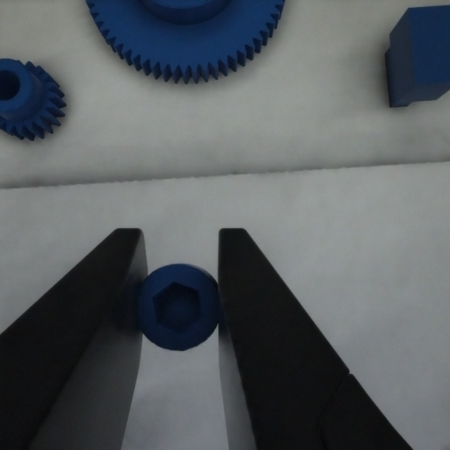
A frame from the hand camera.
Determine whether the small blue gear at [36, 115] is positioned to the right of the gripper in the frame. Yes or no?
no
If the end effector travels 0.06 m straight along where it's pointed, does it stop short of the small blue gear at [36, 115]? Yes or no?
yes
